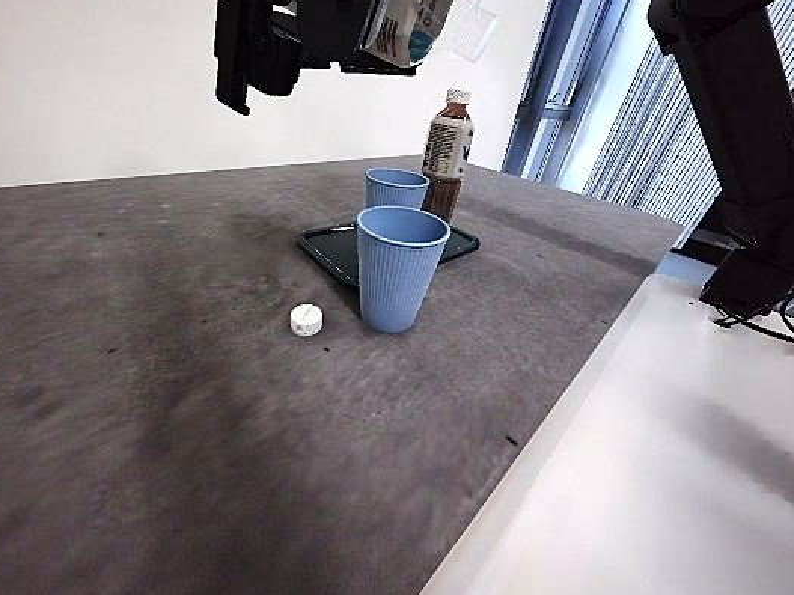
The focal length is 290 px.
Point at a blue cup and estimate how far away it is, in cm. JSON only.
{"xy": [392, 261], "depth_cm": 23.6}
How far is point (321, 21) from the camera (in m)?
0.10
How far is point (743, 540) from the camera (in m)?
0.17
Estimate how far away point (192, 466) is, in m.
0.18
